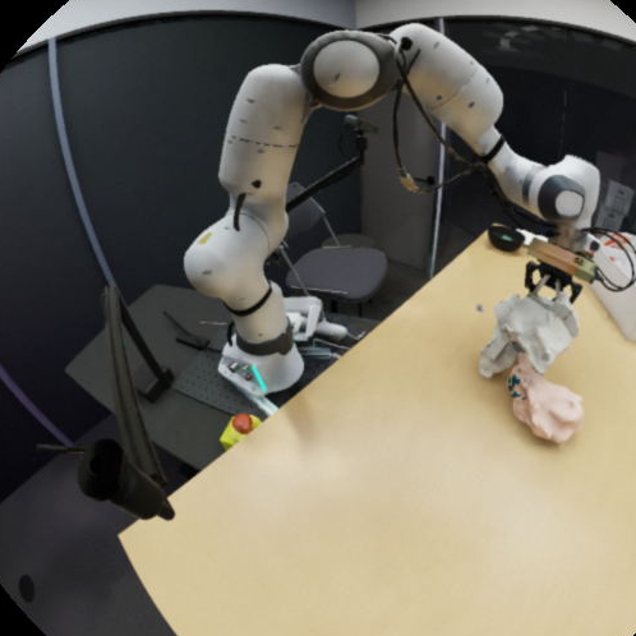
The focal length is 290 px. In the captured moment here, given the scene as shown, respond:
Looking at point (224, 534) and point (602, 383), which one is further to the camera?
point (602, 383)

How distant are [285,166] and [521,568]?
697 millimetres

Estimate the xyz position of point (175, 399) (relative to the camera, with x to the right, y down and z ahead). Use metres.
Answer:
(-0.401, 0.222, 0.733)

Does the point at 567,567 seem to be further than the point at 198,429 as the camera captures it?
No

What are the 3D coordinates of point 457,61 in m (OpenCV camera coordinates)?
(0.162, -0.318, 0.232)

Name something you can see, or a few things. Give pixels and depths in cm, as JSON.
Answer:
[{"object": "light grey cloth", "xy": [542, 335], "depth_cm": 41.1}, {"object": "chair", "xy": [336, 267], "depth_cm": 148.8}]

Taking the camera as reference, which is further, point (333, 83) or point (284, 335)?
point (284, 335)

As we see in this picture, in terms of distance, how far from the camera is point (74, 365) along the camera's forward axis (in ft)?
2.901

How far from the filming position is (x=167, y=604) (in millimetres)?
256

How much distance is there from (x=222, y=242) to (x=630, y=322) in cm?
109.1

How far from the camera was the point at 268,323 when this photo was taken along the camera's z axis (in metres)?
0.558

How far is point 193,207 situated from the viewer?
1729 mm

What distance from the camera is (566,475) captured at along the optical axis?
33.4 cm

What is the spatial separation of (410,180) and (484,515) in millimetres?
505

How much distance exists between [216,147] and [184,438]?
5.833 ft

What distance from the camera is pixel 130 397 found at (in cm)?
28.1

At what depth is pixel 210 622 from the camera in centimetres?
24.1

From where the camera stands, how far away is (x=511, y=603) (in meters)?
0.203
